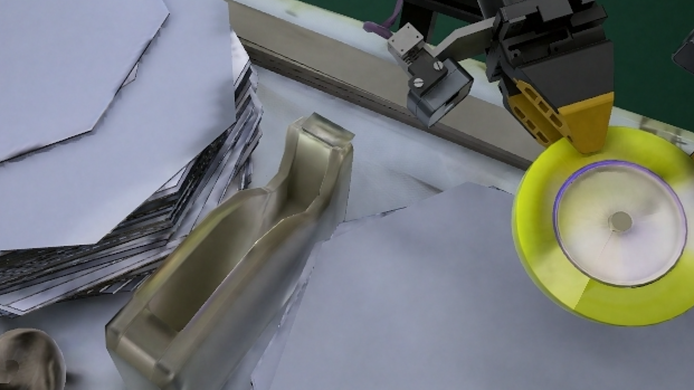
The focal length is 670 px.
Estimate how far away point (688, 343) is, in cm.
52.5
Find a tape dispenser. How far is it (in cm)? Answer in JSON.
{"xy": [225, 319], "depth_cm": 48.0}
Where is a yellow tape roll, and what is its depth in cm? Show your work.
Pixel: (624, 206)
Edges: (619, 126), (619, 326)
Size in the image = 326 - 126 = 200 px
Actual size: about 12.4 cm
Distance from the camera = focal length * actual size / size in the image = 670 * 12.4 / 200 = 41.5 cm
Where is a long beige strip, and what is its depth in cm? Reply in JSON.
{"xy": [319, 59], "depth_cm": 75.6}
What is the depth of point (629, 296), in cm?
40.6
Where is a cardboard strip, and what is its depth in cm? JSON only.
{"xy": [365, 101], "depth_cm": 73.9}
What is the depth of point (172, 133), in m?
0.553
